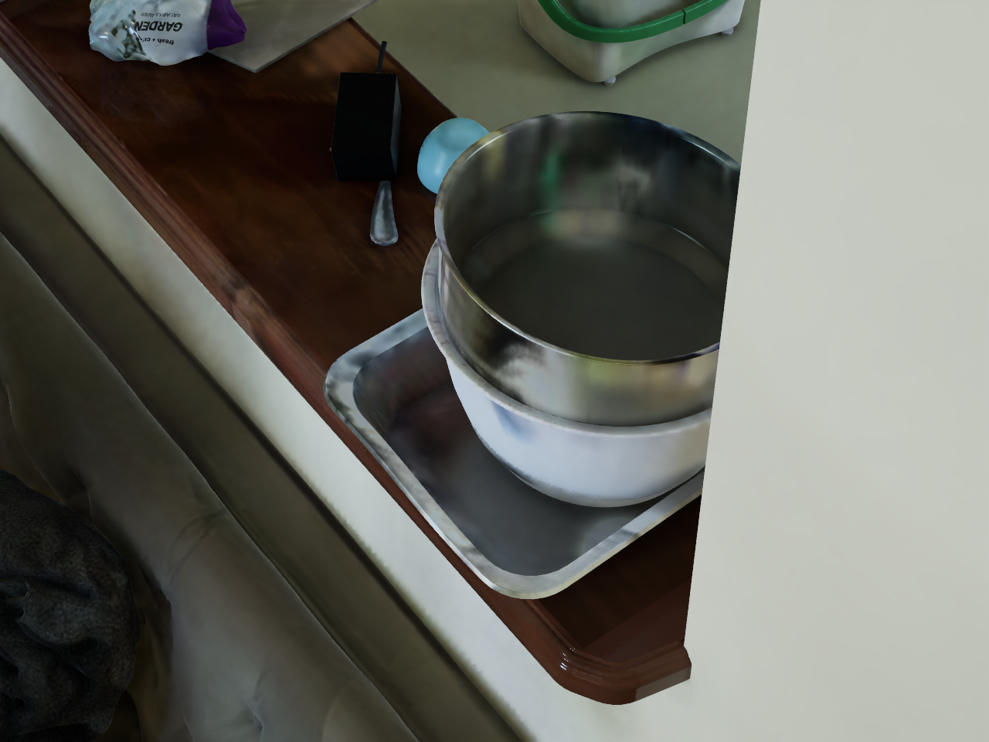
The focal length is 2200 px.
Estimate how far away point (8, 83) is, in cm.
230.6
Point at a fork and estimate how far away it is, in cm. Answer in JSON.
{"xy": [381, 212], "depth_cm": 181.7}
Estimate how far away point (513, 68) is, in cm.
216.3
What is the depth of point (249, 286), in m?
1.772
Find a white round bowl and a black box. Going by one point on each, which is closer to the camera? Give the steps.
White round bowl: pixel (612, 471), depth ≈ 153.1 cm
Black box: pixel (372, 107), depth ≈ 184.2 cm
Comparison: 153.1 < 184.2
Closer to the camera: white round bowl
